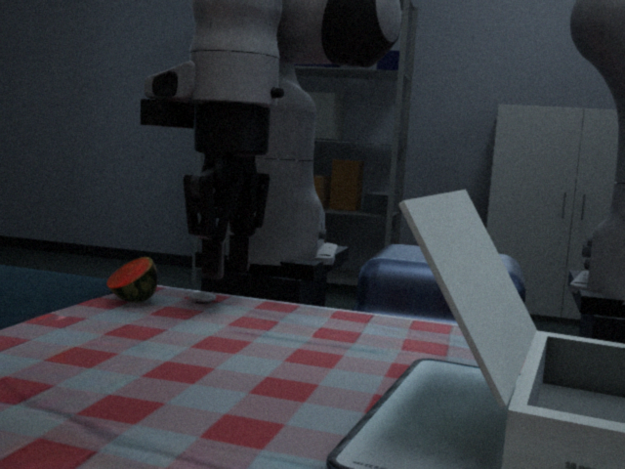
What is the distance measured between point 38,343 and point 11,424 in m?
0.167

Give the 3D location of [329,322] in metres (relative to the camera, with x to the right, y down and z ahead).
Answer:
(0.017, 0.088, 0.698)

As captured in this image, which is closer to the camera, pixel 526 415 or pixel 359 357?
pixel 526 415

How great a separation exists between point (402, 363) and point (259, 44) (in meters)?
0.321

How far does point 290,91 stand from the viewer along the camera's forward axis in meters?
0.932

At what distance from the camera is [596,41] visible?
0.801 m

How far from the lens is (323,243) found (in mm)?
1086

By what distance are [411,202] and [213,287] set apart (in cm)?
60.5

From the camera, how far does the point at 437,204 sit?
431 mm

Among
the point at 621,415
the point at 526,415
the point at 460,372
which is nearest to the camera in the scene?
the point at 526,415

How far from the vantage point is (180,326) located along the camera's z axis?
0.647m

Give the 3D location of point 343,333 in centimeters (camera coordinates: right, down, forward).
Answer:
(2.9, 9.4, 66.1)

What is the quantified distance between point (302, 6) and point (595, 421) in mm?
493

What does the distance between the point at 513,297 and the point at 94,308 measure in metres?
0.409

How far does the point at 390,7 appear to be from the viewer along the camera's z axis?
0.686 m

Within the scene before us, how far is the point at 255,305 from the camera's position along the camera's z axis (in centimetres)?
75.2

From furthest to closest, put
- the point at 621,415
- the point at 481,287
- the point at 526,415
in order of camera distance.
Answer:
1. the point at 621,415
2. the point at 481,287
3. the point at 526,415

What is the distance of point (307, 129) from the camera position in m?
0.941

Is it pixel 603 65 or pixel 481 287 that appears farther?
pixel 603 65

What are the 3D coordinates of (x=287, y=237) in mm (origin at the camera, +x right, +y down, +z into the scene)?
(-33, 5, 936)

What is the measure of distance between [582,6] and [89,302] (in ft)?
2.101

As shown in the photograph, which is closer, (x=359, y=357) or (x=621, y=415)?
(x=621, y=415)

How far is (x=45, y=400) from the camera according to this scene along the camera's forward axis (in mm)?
451
